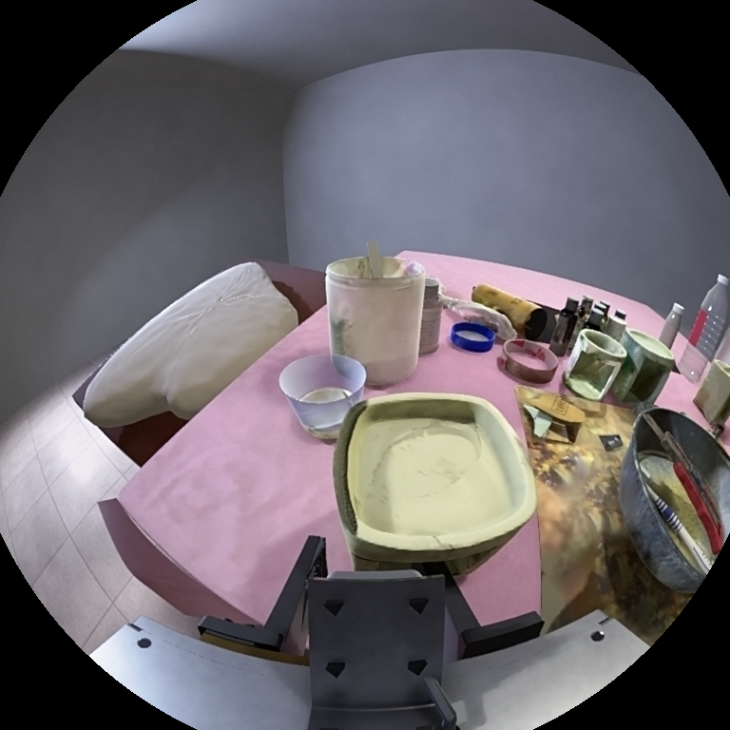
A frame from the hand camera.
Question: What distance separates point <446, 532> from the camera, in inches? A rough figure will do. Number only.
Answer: 4

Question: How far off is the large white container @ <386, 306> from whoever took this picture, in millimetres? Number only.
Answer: 263

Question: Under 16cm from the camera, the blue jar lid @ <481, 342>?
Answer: no

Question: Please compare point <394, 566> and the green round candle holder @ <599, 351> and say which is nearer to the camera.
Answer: point <394, 566>

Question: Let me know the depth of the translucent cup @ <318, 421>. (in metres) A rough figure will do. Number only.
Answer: 0.23

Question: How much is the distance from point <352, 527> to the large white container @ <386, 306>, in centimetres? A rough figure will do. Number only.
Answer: 21

